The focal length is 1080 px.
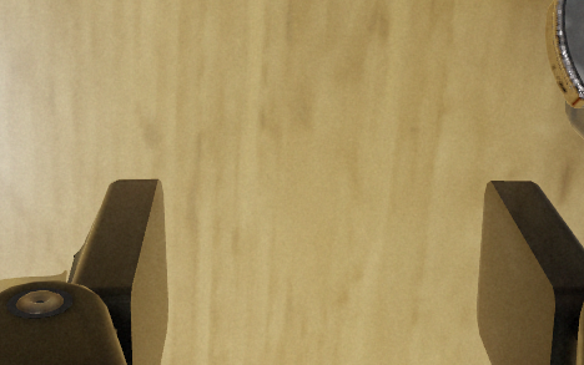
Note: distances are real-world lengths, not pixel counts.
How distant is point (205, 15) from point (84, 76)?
5.1 cm

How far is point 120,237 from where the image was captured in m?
0.121

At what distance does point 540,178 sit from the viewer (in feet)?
1.462

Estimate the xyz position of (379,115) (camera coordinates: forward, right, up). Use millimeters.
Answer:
(424, 35, 27)

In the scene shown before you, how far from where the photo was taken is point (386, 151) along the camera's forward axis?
43.1 centimetres

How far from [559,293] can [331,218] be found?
332mm

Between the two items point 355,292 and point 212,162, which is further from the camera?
point 355,292

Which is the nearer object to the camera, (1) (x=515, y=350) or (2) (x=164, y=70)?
(1) (x=515, y=350)

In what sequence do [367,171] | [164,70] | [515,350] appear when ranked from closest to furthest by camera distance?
1. [515,350]
2. [164,70]
3. [367,171]

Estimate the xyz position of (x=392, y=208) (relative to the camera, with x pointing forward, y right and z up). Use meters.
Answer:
(0.442, 0.041, -0.011)

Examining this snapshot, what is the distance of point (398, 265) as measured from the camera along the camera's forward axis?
45.4 cm

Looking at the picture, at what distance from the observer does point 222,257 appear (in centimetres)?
44.1

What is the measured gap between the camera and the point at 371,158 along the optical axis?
432mm

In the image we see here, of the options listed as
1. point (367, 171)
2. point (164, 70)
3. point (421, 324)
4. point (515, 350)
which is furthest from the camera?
point (421, 324)

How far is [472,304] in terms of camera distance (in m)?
0.466

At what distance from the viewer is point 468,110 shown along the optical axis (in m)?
0.428

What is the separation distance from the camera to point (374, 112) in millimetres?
424

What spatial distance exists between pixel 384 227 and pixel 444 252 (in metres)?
0.029

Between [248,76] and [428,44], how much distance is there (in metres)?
0.070

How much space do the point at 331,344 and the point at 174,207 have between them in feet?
0.310

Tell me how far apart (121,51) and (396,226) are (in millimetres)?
134

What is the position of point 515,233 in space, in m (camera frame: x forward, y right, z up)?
(0.126, 0.026, -0.006)
